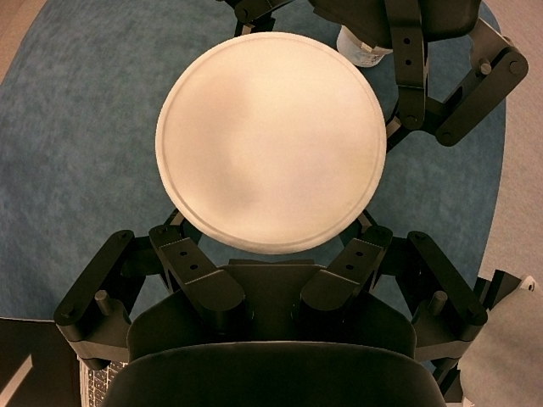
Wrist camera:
camera depth of the spot at pixel (x=521, y=218): 957 millimeters
distance between the spot at pixel (x=158, y=275) and the spot at pixel (x=344, y=224): 178 millimeters
the spot at pixel (x=344, y=224) distance to camera: 104 millimeters
lens-to-spot at pixel (x=75, y=383) distance: 198 millimeters
further back: the spot at pixel (x=461, y=269) or the spot at pixel (x=294, y=181): the spot at pixel (x=461, y=269)
the spot at pixel (x=158, y=275) z-depth: 211 millimeters
the spot at pixel (x=19, y=280) depth estimate: 210 millimeters
